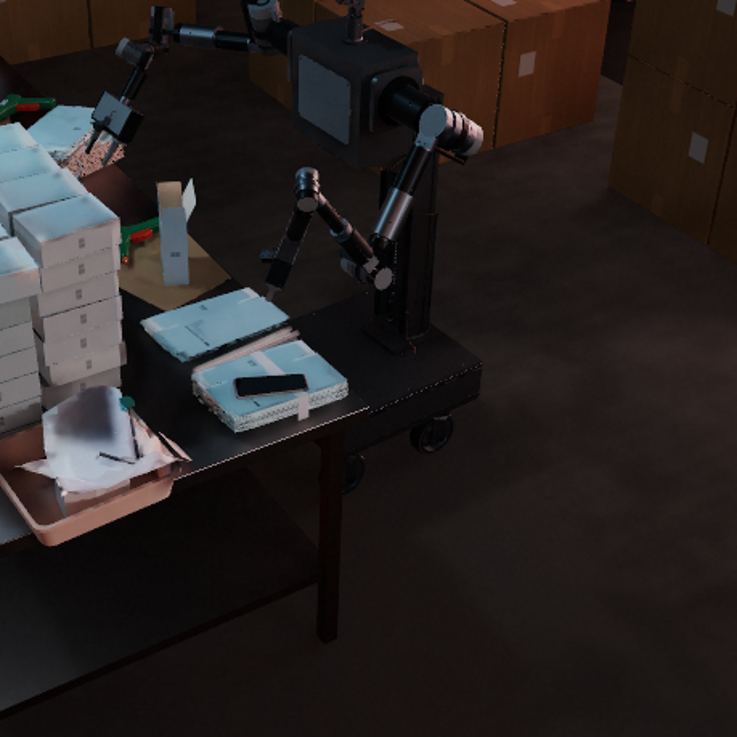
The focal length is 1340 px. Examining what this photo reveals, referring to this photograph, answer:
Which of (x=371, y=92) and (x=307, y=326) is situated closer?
(x=371, y=92)

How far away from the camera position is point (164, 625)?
327.0cm

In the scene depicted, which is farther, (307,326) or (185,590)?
(307,326)

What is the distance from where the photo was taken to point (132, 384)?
316.9cm

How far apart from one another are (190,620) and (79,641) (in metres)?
0.267

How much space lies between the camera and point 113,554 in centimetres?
345.8

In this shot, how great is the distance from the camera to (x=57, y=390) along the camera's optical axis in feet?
10.049

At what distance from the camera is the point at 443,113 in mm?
3157

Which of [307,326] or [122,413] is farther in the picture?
[307,326]

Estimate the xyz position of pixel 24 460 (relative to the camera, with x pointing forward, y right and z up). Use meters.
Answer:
(2.910, -0.745, -0.199)

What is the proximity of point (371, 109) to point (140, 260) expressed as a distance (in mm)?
774

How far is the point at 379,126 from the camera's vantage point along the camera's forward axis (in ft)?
11.013

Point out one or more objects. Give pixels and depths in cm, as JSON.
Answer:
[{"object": "salmon-orange plastic tray", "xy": [121, 495], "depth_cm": 273.7}, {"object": "white box", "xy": [93, 232], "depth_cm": 287.0}]

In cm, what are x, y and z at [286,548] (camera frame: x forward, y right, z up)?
(350.4, -21.3, -46.7)

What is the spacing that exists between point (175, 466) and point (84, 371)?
403 millimetres

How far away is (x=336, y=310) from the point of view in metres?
4.198

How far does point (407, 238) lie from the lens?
12.517ft

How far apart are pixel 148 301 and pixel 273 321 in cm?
34.5
